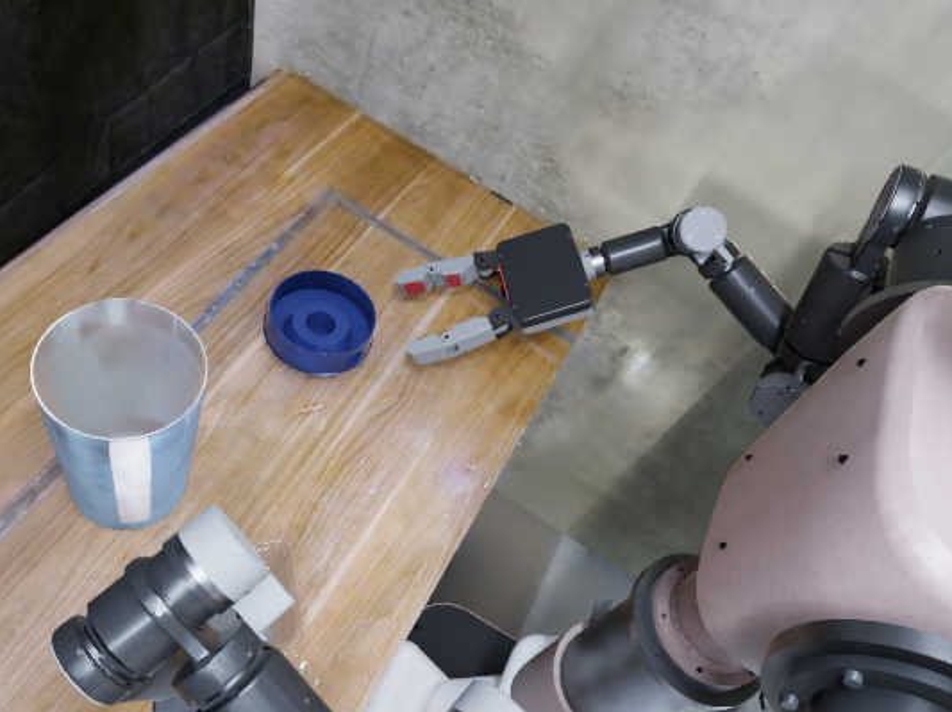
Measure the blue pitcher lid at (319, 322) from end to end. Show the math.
Actual span ≈ 15.7 cm
Edge pixels: (268, 309), (373, 336)
Span in the image = √((373 - 268)² + (336 - 309)²) = 108 px
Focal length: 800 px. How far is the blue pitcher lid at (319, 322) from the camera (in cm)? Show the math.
Distance = focal length × actual span / span in the image = 800 × 15.7 / 108 = 116.3 cm
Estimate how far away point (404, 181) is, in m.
1.441
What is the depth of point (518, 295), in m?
1.140
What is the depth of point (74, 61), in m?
1.060
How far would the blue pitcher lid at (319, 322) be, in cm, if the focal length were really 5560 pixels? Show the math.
Distance = focal length × actual span / span in the image = 5560 × 15.7 / 108 = 808.3 cm
